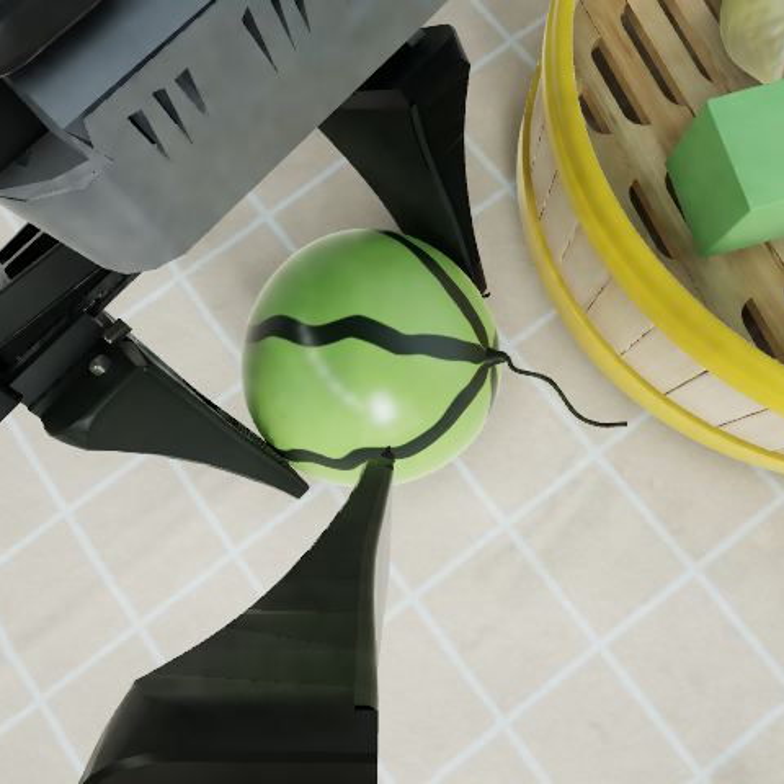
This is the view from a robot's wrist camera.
Compared with the jaws, the green cube block at pixel (739, 180) is off to the right.
Pixel (775, 565) is positioned to the gripper's right.
In the gripper's forward direction, the gap from the tips to the green cube block at pixel (739, 180) measures 7.6 centimeters.
The gap between the jaw tips and pixel (463, 446) is about 5.8 centimeters.
In the photo, the green striped watermelon ball at pixel (356, 355) is found to the left of the gripper.
The gap between the jaw tips and pixel (449, 492) is about 9.7 centimeters.
The remaining forward travel before the fingers are even with the green striped watermelon ball at pixel (356, 355) is 3.8 centimeters.
